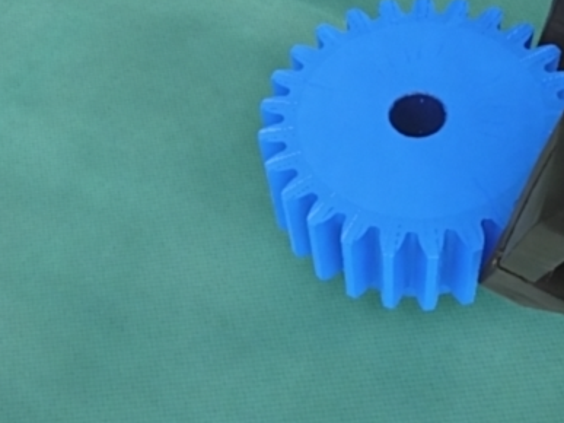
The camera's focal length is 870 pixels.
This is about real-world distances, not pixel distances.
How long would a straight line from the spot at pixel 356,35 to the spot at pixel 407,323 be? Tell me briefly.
Just about 8.2cm.
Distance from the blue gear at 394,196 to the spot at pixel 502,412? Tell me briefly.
About 7.0cm apart.
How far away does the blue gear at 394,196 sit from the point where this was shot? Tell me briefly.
Close to 21.0cm.
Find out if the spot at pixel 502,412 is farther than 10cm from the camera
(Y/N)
Y
